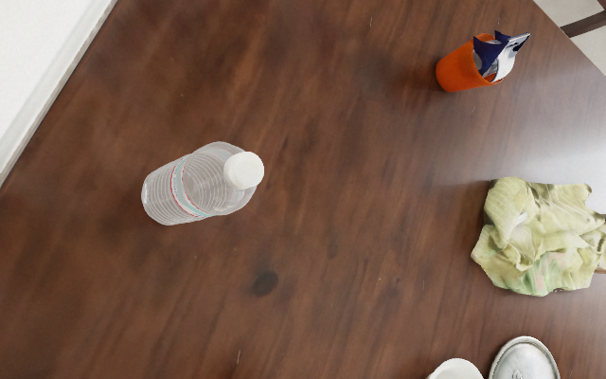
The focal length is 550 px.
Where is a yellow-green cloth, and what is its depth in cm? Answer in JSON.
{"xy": [566, 243], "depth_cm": 94.0}
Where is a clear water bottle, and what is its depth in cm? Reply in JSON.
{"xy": [195, 176], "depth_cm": 46.4}
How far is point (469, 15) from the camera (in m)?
0.93
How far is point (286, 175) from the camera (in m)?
0.69
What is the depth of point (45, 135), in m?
0.55
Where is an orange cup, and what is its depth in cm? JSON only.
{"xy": [459, 65], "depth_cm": 81.8}
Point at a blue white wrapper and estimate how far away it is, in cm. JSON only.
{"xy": [488, 57], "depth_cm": 78.3}
